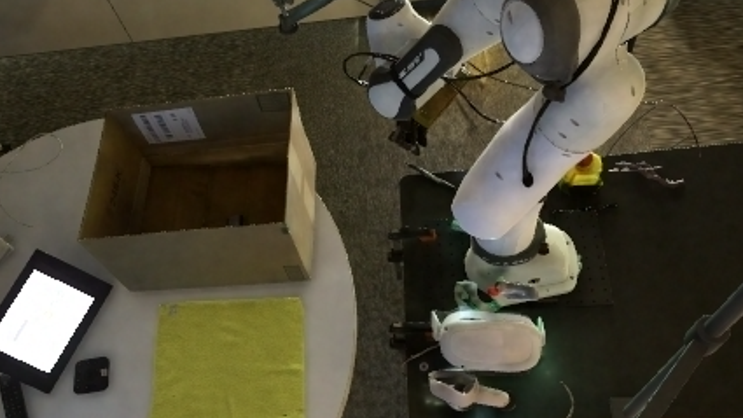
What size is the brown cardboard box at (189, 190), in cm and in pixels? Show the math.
Physical size: about 52.6 cm
Endpoints: (87, 197), (314, 183)
Apparent size = sqrt((314 - 87)^2 + (197 - 183)^2) = 227 px
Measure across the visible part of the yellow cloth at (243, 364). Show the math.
Physical size: about 36.0 cm
Endpoints: (154, 366), (304, 363)
Apparent size = sqrt((304 - 154)^2 + (366 - 363)^2) = 150 px
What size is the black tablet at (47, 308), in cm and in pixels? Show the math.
Physical size: about 29.9 cm
Endpoints: (8, 375), (73, 265)
Apparent size = sqrt((73 - 8)^2 + (375 - 265)^2) = 128 px
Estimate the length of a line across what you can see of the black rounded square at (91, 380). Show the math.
Physical size: about 8.4 cm
Endpoints: (91, 358), (91, 393)
Apparent size = 393 - 358 = 35 px
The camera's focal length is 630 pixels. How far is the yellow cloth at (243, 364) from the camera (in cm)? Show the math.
Depth = focal length * physical size / apparent size = 630 * 36.0 / 150 = 151.2 cm
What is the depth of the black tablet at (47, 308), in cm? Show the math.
Depth = focal length * physical size / apparent size = 630 * 29.9 / 128 = 147.2 cm
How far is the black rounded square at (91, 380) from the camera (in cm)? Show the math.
Depth = focal length * physical size / apparent size = 630 * 8.4 / 35 = 151.2 cm
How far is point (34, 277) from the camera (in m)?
1.551
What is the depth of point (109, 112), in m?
1.538
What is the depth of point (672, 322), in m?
1.253
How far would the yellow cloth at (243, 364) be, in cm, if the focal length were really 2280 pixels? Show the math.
Depth = focal length * physical size / apparent size = 2280 * 36.0 / 150 = 547.2 cm
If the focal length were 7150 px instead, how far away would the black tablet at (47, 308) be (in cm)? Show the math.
Depth = focal length * physical size / apparent size = 7150 * 29.9 / 128 = 1670.2 cm
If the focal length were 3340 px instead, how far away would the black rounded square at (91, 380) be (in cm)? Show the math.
Depth = focal length * physical size / apparent size = 3340 * 8.4 / 35 = 801.6 cm
